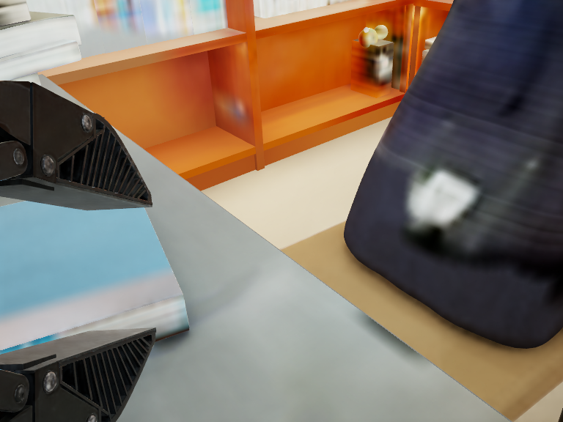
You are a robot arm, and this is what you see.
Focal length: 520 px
Query: does the spot at pixel column 53, row 357 sit closer to the lens than the spot at pixel column 407, row 275 does
Yes or no?
Result: yes
Query: Where along the depth axis is the spot at pixel column 74, row 323, counting from the camera?
Result: about 25.7 centimeters
Query: how far between the spot at pixel column 407, row 275 and the spot at pixel column 53, row 357
Result: about 59.4 centimeters
Query: How far is the spot at pixel column 491, row 139 from me, looking through this camera?
Result: about 64.8 centimeters
